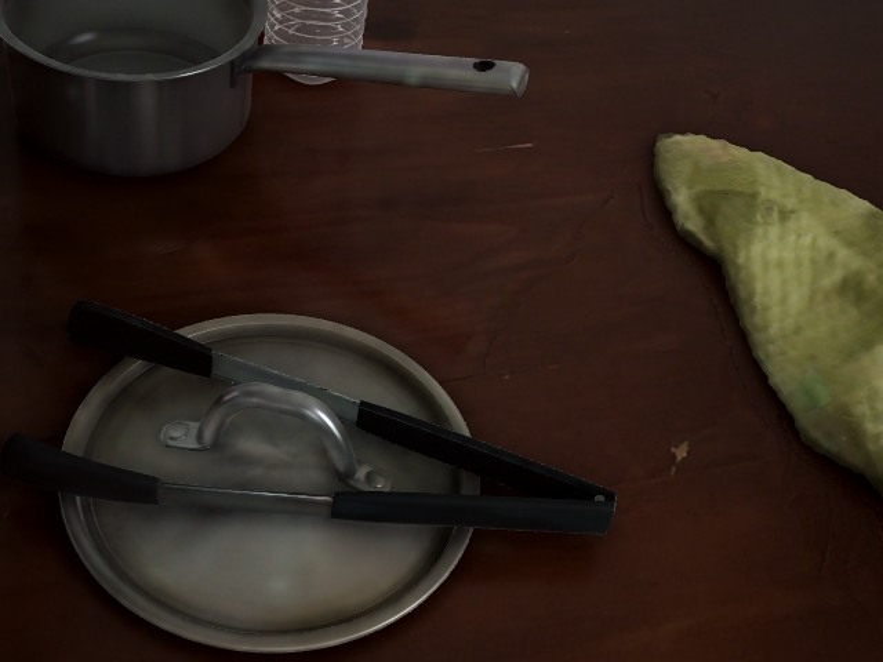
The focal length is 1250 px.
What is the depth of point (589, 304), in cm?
69.6
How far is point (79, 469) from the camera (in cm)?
53.2
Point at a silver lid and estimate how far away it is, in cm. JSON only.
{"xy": [243, 607], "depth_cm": 53.0}
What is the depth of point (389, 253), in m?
0.70
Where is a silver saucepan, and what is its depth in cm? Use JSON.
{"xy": [111, 76], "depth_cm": 65.1}
